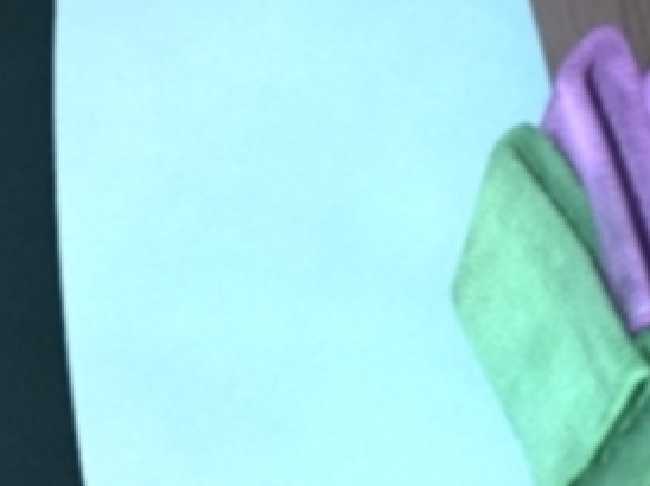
* **distance the spot at pixel column 221, row 451 to the purple folded cloth located at column 644, row 171:** 11.7 in
* **depth of the purple folded cloth located at column 644, row 171:** 11.2 in
* **the spot at pixel column 271, row 98 camera distance:** 20.2 in
